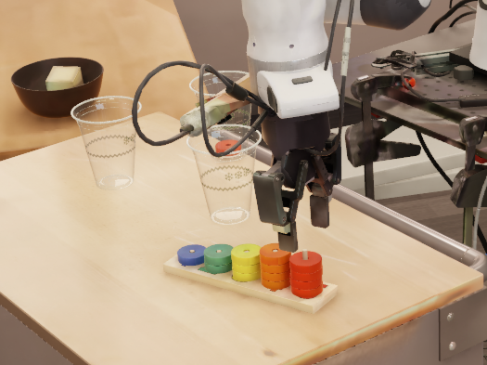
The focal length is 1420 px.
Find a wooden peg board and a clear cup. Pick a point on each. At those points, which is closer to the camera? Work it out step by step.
Wooden peg board: at (312, 305), depth ≈ 159.5 cm
Clear cup: at (108, 157), depth ≈ 189.6 cm
Depths: 159.5 < 189.6
Closer: wooden peg board
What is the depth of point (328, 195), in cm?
159.8
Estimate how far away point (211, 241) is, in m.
1.776
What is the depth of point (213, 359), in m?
1.525
